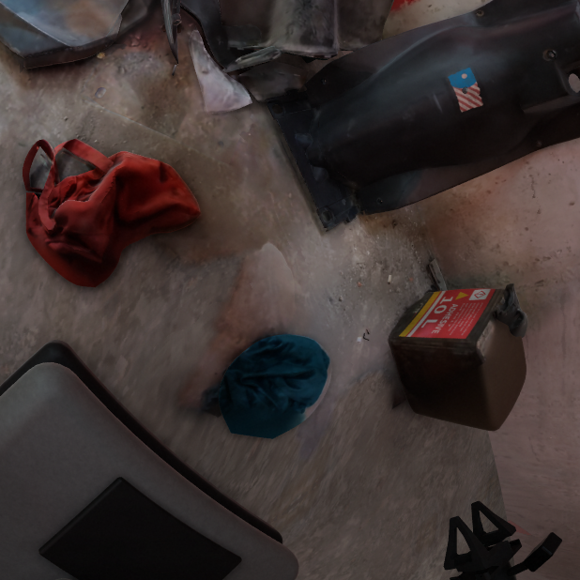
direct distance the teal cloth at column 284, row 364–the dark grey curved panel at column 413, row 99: 0.51 meters
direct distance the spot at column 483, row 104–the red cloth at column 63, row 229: 0.64 meters
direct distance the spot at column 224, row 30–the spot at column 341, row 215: 0.43 meters
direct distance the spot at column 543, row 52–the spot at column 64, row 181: 0.73 meters
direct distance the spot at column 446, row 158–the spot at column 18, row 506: 0.81 meters
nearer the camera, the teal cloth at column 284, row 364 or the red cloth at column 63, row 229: The red cloth
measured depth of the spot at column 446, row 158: 0.60 meters
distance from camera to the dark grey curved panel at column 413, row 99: 0.53 meters
